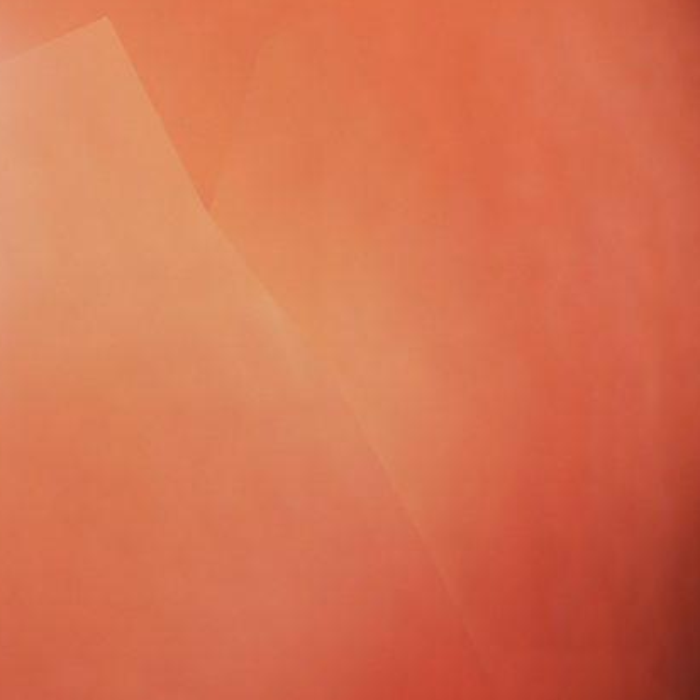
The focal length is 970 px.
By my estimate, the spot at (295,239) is 2.7 centimeters from the camera.
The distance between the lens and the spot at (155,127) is 2.6 centimeters.
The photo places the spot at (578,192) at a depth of 3.0 centimeters.
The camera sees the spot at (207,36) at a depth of 2.7 centimeters.
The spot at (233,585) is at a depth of 2.7 centimeters.
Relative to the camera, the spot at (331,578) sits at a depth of 2.7 centimeters.
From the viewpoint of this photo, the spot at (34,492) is 2.6 centimeters away.
